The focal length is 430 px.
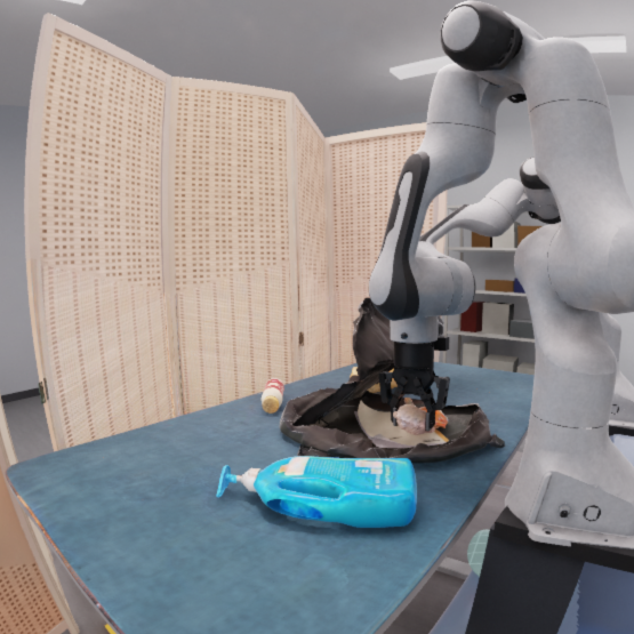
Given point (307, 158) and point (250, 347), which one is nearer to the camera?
point (250, 347)

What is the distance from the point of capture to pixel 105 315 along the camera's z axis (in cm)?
92.1

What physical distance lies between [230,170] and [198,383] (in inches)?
25.40

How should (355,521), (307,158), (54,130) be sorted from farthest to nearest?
1. (307,158)
2. (54,130)
3. (355,521)

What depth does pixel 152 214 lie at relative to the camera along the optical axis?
107.7 cm

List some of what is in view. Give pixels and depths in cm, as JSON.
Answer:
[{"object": "blue pump detergent bottle", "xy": [367, 495], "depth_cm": 49.8}]

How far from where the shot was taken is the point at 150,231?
1.071 metres

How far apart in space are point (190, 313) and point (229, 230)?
27.3 cm

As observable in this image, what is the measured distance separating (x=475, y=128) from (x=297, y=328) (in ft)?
3.059

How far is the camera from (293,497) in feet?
1.673

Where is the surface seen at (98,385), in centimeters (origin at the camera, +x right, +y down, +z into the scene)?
(-50.9, 15.0, 89.2)

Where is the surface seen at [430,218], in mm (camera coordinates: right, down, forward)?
(436, -386, 1587)

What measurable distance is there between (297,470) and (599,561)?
0.427 meters

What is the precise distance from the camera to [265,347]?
133.1 centimetres

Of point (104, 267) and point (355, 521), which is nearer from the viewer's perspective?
point (355, 521)

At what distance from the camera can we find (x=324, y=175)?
5.878 ft

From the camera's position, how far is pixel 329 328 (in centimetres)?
187.4

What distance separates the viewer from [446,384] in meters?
0.729
